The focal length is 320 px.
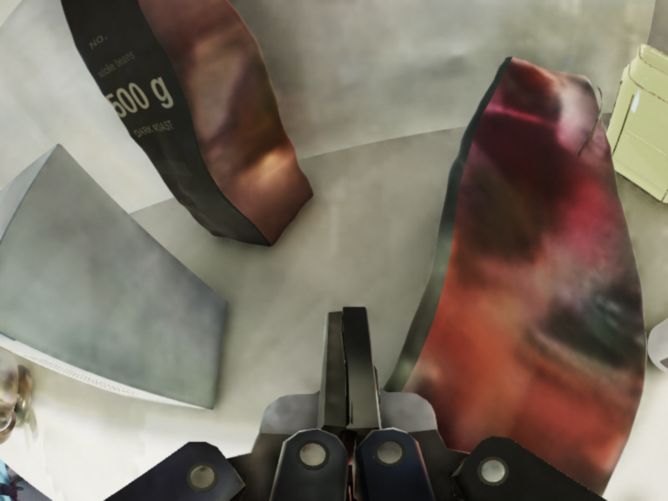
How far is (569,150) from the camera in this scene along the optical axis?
11.8 cm

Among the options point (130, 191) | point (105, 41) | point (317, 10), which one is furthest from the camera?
point (130, 191)

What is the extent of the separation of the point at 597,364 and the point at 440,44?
18.7cm

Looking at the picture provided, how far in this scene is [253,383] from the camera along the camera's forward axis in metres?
0.157

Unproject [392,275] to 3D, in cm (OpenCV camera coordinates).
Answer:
(3.1, 1.3, 17.0)

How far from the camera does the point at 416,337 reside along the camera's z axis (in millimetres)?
90

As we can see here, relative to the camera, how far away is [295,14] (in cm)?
14.7

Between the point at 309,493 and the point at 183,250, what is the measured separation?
216 mm

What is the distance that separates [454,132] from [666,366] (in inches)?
8.07

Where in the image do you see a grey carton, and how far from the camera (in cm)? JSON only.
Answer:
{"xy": [63, 251], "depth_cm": 8.2}

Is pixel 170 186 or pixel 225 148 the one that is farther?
pixel 170 186

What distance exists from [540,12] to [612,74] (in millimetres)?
93

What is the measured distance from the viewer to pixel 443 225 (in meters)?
0.106

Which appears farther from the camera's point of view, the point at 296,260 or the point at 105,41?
the point at 296,260

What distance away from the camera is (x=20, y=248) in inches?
2.56

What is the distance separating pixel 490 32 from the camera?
0.500 feet

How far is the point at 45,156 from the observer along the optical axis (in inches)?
3.12

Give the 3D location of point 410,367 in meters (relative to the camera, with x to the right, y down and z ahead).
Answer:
(0.022, 0.033, 0.085)
